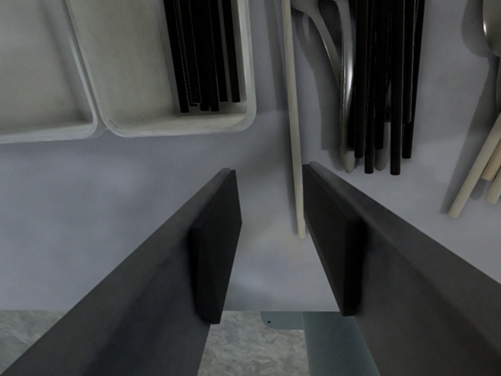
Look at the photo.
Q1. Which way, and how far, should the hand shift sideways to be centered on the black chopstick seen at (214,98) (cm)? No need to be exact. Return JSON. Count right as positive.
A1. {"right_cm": -4}

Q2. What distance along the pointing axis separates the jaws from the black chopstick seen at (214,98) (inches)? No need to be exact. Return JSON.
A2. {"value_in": 3}

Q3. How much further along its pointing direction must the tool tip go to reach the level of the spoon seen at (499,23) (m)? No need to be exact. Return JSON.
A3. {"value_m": 0.06}

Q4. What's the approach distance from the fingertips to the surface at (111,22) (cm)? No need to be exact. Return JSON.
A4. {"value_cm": 5}

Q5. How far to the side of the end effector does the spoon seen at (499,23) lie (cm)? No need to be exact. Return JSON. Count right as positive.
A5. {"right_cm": 15}

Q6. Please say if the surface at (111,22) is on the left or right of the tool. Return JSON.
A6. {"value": "left"}

